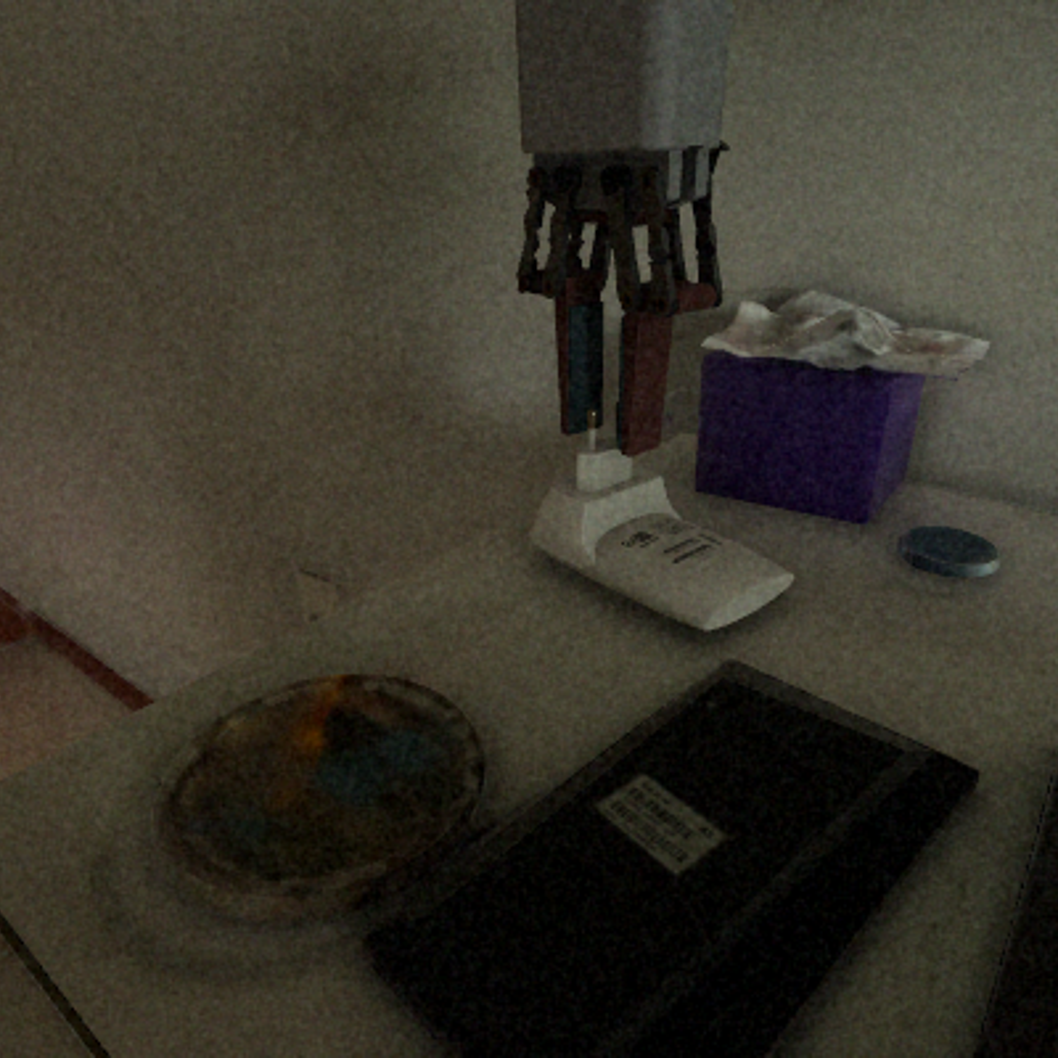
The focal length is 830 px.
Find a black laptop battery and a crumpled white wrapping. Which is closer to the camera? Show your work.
Black laptop battery: pixel (519, 940), depth: about 19.3 cm
Crumpled white wrapping: pixel (882, 347), depth: about 40.3 cm
Depths: 19.3 < 40.3
Answer: black laptop battery
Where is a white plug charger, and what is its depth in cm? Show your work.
Location: (614, 527)
Endpoints: (576, 474), (728, 623)
Size in pixels = sqrt((728 - 576)^2 + (623 - 474)^2) = 213 px
Real size: about 9.7 cm
Depth = focal length * real size / size in pixels = 830 * 9.7 / 213 = 37.8 cm
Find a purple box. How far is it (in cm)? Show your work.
Location: (792, 413)
Endpoints: (698, 415), (909, 453)
Size in pixels = sqrt((909 - 698)^2 + (453 - 415)^2) = 214 px
Real size: about 12.1 cm
Depth = focal length * real size / size in pixels = 830 * 12.1 / 214 = 46.9 cm
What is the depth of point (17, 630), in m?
1.728
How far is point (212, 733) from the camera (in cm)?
27.5
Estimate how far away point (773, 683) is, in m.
0.289
